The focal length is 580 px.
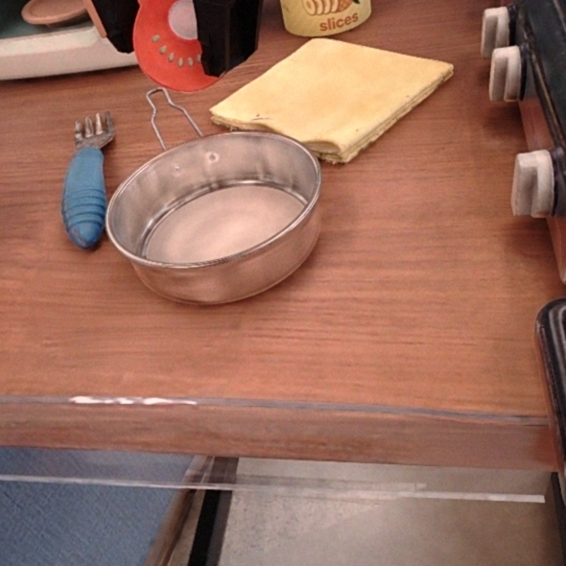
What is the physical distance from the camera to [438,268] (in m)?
0.240

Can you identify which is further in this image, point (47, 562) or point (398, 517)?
point (398, 517)

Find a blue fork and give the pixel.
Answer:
[78,218]

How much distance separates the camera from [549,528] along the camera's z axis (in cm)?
83.0

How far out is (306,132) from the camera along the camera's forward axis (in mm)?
317

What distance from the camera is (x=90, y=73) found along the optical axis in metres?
0.448

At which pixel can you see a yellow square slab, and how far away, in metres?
[305,87], 0.354 metres

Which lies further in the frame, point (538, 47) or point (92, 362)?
point (538, 47)

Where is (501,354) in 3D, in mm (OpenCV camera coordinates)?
(78, 25, 206)

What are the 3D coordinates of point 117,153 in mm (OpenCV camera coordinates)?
(-101, -79, 354)

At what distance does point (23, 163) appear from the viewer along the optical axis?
1.206 ft

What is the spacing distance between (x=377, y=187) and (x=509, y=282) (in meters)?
0.085

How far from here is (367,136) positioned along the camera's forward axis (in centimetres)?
31.0

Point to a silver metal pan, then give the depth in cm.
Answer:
[211,215], 29.1 cm

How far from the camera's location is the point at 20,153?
37.7cm

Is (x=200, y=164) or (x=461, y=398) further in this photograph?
(x=200, y=164)

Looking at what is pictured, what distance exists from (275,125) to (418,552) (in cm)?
73.1

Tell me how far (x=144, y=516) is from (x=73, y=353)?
0.720 metres

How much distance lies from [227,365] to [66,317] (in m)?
0.086

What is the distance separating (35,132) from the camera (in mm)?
395
